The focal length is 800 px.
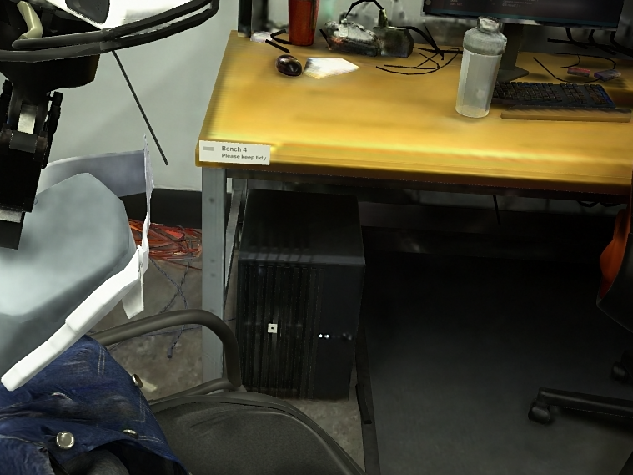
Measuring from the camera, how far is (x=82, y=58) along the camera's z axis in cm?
50.5

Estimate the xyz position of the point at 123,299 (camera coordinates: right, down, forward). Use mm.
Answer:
(-128, 41, 535)

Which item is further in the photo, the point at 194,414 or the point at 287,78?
the point at 287,78

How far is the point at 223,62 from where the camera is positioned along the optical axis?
2189mm

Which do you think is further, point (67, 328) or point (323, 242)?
point (323, 242)

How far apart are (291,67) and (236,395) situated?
99.8 cm

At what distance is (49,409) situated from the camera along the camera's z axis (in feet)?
2.400

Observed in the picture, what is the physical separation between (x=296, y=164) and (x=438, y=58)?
0.856 metres

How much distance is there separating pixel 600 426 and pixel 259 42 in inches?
57.16

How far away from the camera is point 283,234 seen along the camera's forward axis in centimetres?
202.3

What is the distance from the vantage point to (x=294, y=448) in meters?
1.392

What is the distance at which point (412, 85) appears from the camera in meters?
2.144

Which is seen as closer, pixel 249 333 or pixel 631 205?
pixel 631 205

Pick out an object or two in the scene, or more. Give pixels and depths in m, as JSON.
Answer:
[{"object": "clear bottle", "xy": [478, 61], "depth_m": 1.896}, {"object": "red cup", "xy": [299, 19], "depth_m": 2.320}]

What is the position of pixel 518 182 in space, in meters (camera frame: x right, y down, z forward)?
(0.439, -0.120, 1.738)

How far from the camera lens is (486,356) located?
2.391m

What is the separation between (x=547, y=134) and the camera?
191.3 cm

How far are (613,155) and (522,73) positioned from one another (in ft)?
1.746
